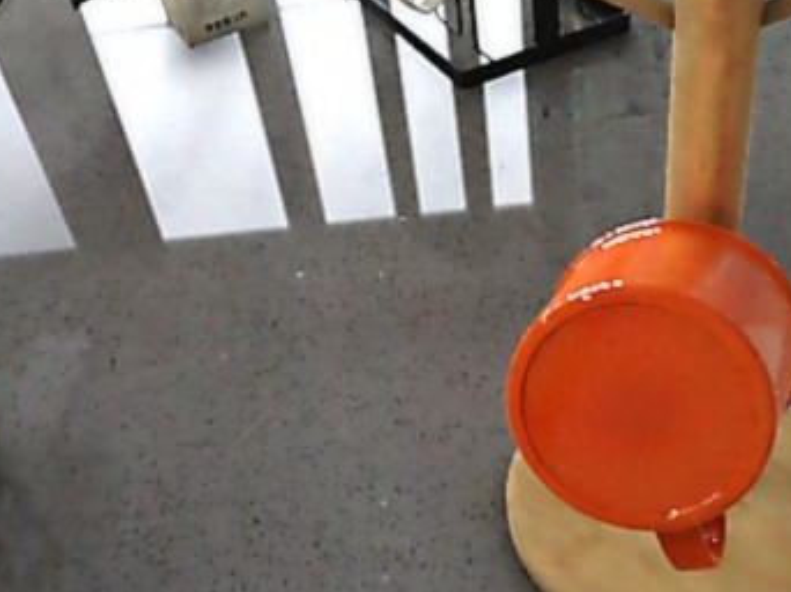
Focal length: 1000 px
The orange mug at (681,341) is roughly 61 millimetres across.
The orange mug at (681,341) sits 236 millimetres from the camera.
